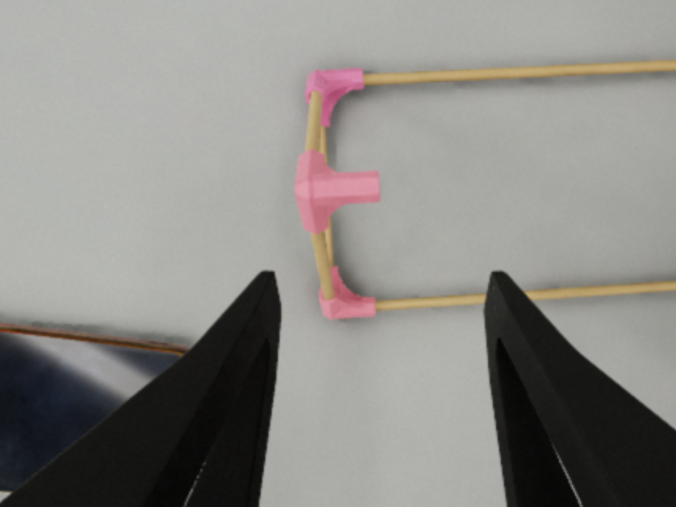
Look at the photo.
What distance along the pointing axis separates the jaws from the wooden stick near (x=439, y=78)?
13.9 centimetres.
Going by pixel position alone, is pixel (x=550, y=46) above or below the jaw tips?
Above.
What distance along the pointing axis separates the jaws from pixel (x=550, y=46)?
15.7 centimetres.
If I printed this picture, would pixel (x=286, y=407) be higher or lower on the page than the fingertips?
Lower.
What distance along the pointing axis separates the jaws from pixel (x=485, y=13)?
16.4 centimetres.
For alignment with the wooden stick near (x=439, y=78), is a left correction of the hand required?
No.
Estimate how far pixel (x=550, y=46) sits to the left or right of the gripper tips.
Right 7.7 centimetres.
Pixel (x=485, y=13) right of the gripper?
Yes.
